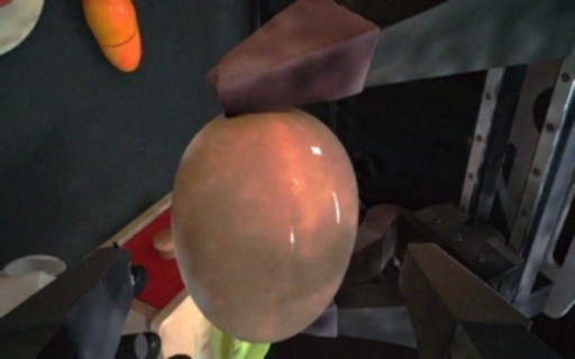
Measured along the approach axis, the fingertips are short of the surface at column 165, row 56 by 37.3 cm.
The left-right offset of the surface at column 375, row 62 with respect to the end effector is 2.2 cm right.
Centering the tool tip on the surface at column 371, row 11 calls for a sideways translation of 2.2 cm right.
